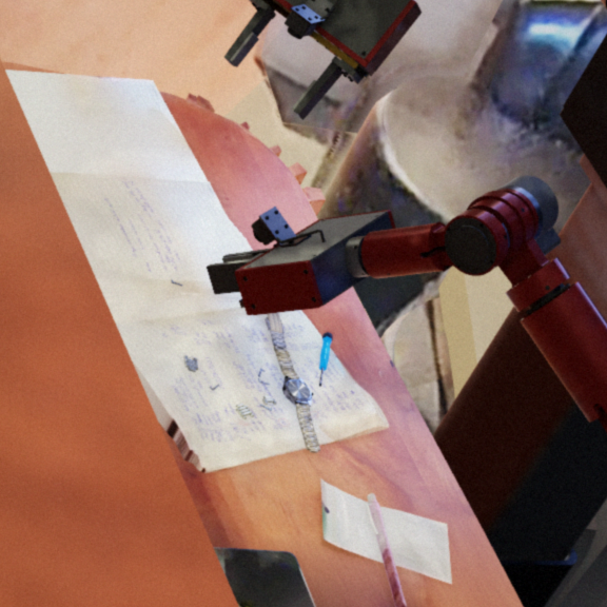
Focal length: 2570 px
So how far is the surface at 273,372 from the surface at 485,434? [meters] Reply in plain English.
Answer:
Around 0.33 meters, point to point.
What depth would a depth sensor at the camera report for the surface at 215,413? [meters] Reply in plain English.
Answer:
Roughly 2.39 meters.
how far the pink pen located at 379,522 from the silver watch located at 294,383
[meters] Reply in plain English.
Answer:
Somewhere around 0.18 meters.
